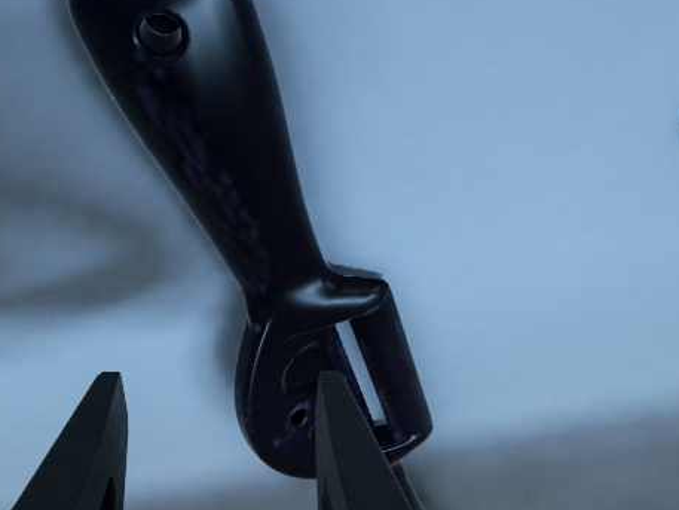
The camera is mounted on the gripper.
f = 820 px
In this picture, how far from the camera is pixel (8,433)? 19.1 cm
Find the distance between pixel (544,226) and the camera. 15.4 cm
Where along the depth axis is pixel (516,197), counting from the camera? 14.8 cm
